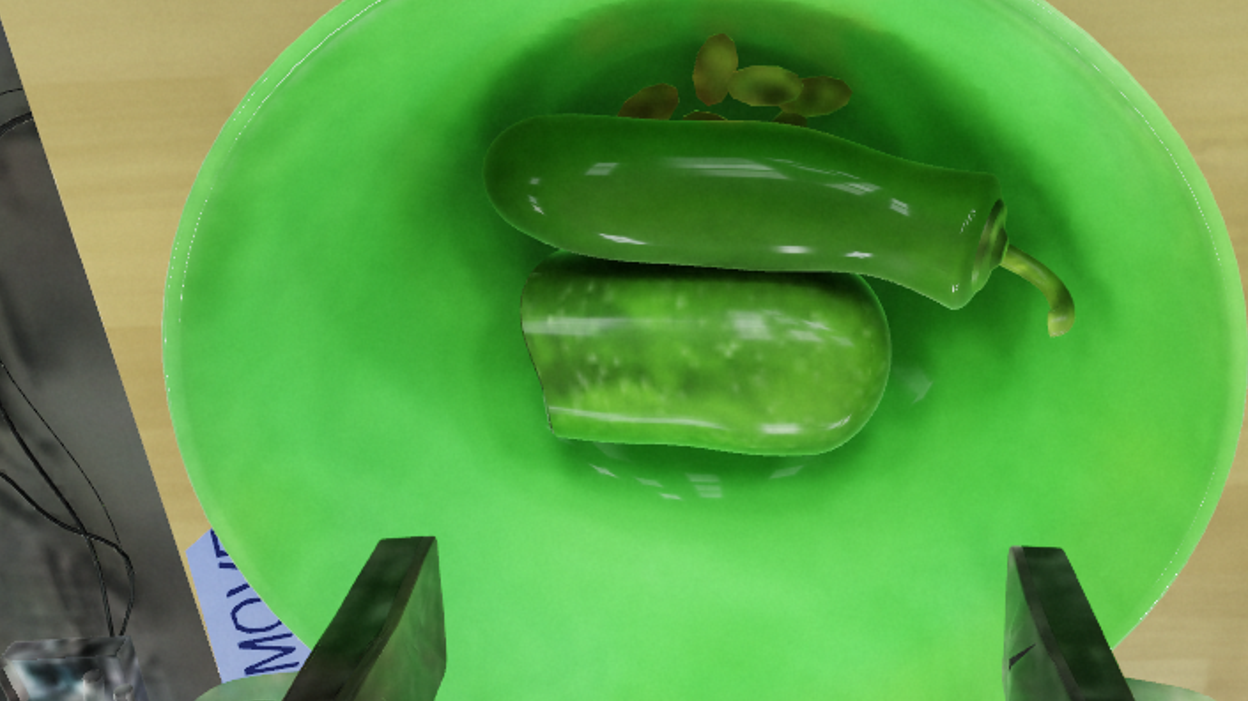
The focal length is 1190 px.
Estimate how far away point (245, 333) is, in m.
0.184
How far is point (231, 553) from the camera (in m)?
0.187
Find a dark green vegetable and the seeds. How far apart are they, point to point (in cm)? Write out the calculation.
Dark green vegetable: pixel (811, 186), depth ≈ 19.9 cm
Seeds: pixel (788, 91), depth ≈ 21.9 cm
Difference in the image plane ≈ 1.9 cm
Depth difference = 21.9 - 19.9 = 2.0 cm
Distance = √(difference in the image plane² + depth difference²) = √(1.9² + 2.0²) = 2.8 cm
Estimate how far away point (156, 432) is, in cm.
26.3
